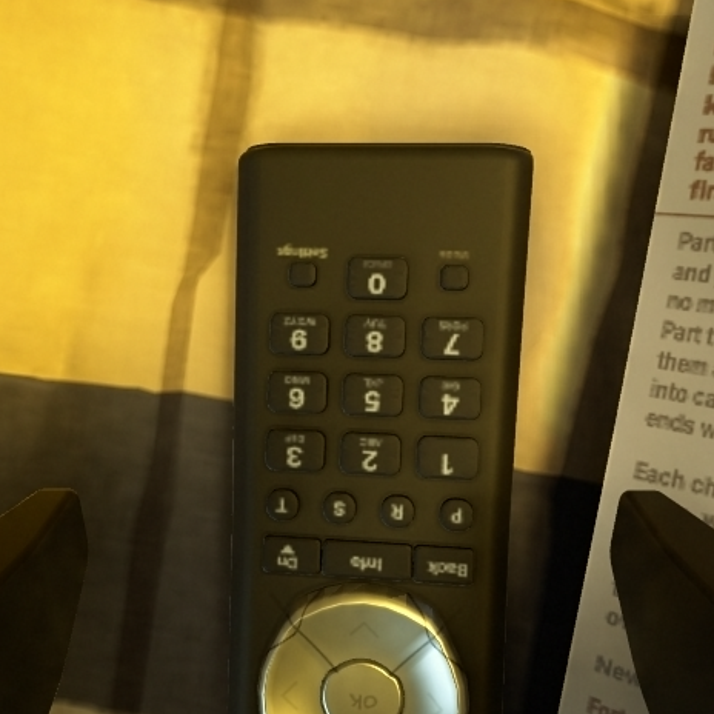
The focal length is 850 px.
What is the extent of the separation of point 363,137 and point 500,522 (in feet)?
0.23

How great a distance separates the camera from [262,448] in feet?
0.47

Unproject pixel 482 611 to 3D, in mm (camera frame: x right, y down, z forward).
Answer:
(20, 41, 136)

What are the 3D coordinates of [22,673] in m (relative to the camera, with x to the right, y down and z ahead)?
(-0.033, 0.031, 0.082)

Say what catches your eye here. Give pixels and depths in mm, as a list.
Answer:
- black remote (365, 254): 141 mm

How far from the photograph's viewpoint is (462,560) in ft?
0.45

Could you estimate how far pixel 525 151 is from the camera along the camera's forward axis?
0.465ft

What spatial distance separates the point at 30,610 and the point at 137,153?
95 millimetres

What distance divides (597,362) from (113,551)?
0.10m

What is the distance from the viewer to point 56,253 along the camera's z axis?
154 millimetres

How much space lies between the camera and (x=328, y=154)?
142mm

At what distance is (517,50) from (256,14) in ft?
0.15

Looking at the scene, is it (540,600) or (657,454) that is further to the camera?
(540,600)

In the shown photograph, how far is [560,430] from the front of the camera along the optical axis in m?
0.16

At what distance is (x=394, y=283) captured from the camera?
138mm

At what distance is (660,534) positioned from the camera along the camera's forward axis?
3.39 inches

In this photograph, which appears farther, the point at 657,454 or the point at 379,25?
the point at 379,25
